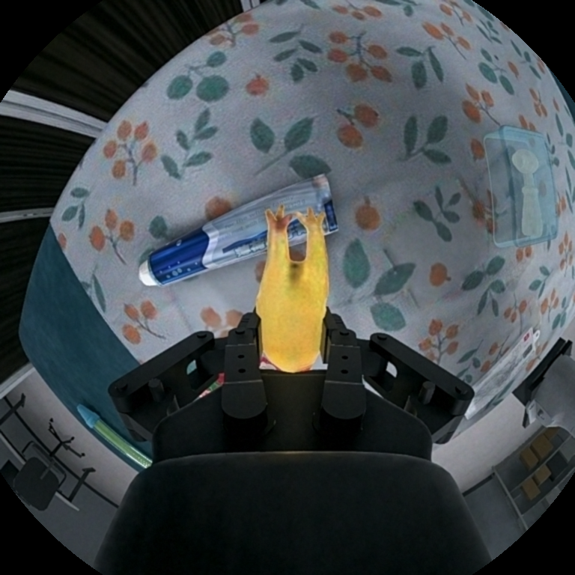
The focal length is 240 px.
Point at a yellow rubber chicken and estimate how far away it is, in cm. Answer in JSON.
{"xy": [292, 296], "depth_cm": 12.2}
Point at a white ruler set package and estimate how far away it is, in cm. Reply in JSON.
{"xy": [513, 359], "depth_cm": 24.1}
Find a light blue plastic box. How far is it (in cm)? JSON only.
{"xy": [499, 216], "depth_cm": 17.9}
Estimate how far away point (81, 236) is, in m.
0.208
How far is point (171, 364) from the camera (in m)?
0.081
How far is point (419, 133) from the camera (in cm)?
17.2
